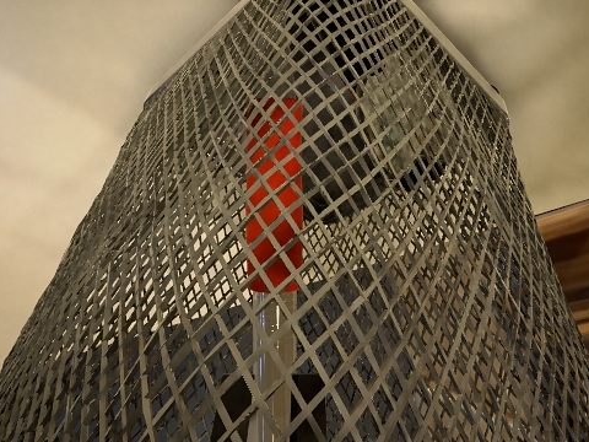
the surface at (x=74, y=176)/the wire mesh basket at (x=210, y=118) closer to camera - the wire mesh basket at (x=210, y=118)
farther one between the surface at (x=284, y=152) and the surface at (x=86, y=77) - the surface at (x=86, y=77)
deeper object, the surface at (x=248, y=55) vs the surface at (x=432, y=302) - the surface at (x=248, y=55)
